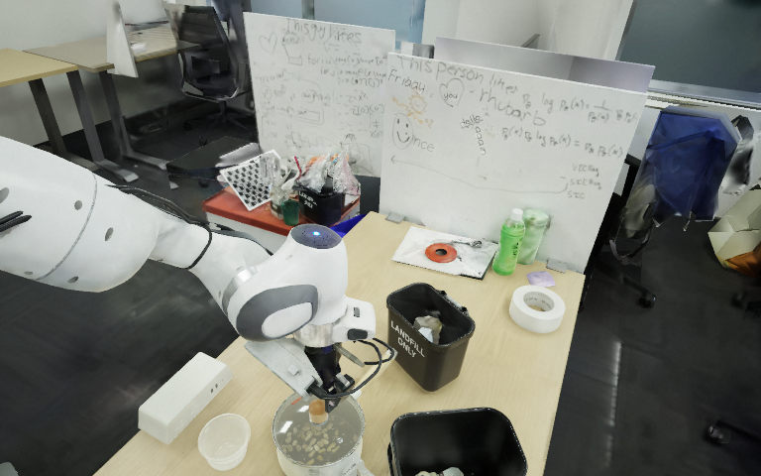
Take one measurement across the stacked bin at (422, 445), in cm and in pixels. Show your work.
Real size ≈ 19.6 cm
Edge pixels: (390, 441), (518, 441)
Size in the image = 518 - 390 = 128 px
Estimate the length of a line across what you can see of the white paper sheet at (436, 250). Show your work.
Real size ≈ 28.5 cm
Edge pixels: (401, 243), (491, 262)
Size in the image = √((491 - 401)² + (262 - 243)²) = 92 px
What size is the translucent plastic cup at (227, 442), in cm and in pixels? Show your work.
Real size ≈ 9.3 cm
Edge pixels: (199, 435), (247, 447)
Size in the image = √((247 - 199)² + (447 - 435)²) = 49 px
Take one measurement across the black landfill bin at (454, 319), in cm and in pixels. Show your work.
Real size ≈ 22.0 cm
Edge pixels: (389, 293), (461, 365)
Size in the image = √((461 - 389)² + (365 - 293)²) = 102 px
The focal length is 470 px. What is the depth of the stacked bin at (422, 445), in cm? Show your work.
Depth = focal length · real size / size in the image = 470 · 19.6 / 128 = 72.0 cm
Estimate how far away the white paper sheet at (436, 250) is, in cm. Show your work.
Depth = focal length · real size / size in the image = 470 · 28.5 / 92 = 145.6 cm
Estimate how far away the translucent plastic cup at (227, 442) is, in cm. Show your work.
Depth = focal length · real size / size in the image = 470 · 9.3 / 49 = 89.2 cm
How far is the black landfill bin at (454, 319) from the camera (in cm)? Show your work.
Depth = focal length · real size / size in the image = 470 · 22.0 / 102 = 101.4 cm
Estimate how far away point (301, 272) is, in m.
0.608
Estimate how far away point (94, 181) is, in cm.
42.4
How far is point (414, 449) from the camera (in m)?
0.787
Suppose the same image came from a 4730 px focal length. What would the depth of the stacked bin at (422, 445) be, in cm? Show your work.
Depth = focal length · real size / size in the image = 4730 · 19.6 / 128 = 724.3 cm
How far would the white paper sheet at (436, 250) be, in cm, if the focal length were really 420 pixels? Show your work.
Depth = focal length · real size / size in the image = 420 · 28.5 / 92 = 130.1 cm
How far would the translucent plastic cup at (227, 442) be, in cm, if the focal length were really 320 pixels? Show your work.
Depth = focal length · real size / size in the image = 320 · 9.3 / 49 = 60.7 cm
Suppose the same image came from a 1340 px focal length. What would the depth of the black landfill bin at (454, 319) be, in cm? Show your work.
Depth = focal length · real size / size in the image = 1340 · 22.0 / 102 = 289.0 cm
